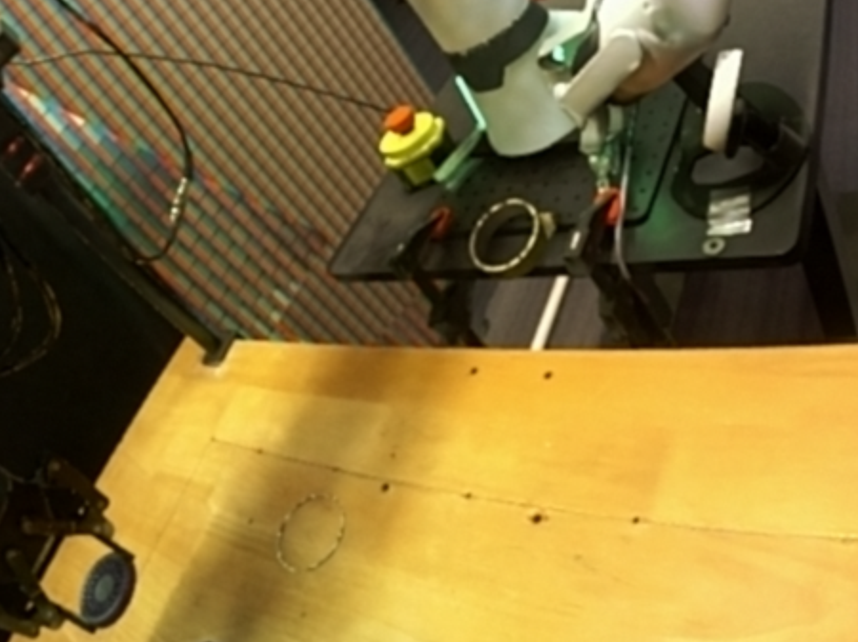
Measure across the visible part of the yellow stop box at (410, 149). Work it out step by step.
Real size ≈ 9.3 cm
Opposite edges: (387, 163), (447, 129)
Size in the image = √((447 - 387)² + (163 - 129)²) = 69 px
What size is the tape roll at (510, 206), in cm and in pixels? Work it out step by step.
Real size ≈ 8.4 cm
Opposite edges: (491, 277), (528, 203)
Size in the image = √((528 - 491)² + (277 - 203)²) = 83 px
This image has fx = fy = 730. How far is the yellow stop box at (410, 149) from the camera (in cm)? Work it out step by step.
Depth = focal length · real size / size in the image = 730 · 9.3 / 69 = 98.4 cm
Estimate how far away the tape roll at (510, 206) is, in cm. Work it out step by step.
Depth = focal length · real size / size in the image = 730 · 8.4 / 83 = 73.9 cm
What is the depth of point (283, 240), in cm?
149.8
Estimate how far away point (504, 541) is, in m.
0.497
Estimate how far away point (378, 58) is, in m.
1.762
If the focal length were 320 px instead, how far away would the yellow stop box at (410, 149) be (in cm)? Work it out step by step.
Depth = focal length · real size / size in the image = 320 · 9.3 / 69 = 43.1 cm
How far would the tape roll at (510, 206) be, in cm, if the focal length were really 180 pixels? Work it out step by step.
Depth = focal length · real size / size in the image = 180 · 8.4 / 83 = 18.2 cm
